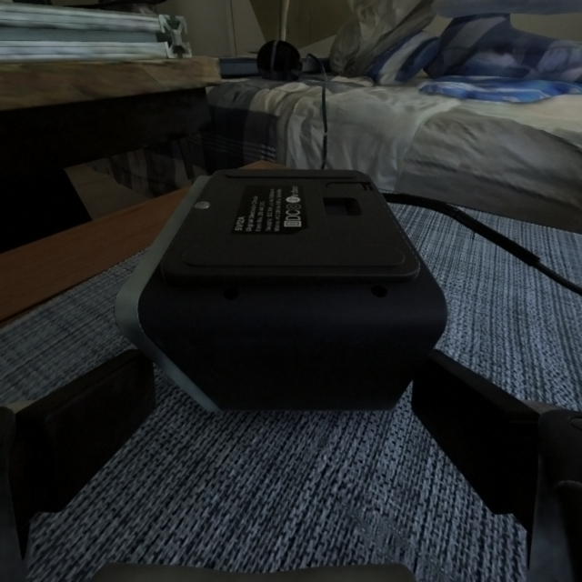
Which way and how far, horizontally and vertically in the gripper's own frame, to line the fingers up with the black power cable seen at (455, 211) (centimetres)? 6.8 centimetres to the right / 5.8 centimetres up
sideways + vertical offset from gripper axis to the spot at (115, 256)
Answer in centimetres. 12.3 centimetres to the left / 4.1 centimetres up
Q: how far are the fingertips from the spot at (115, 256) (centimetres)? about 16.0 centimetres
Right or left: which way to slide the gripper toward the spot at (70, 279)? left
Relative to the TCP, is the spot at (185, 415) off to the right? nope
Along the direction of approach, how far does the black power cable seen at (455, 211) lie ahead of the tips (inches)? about 0.5 inches
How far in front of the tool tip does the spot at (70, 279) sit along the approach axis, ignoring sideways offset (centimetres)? about 7.3 centimetres
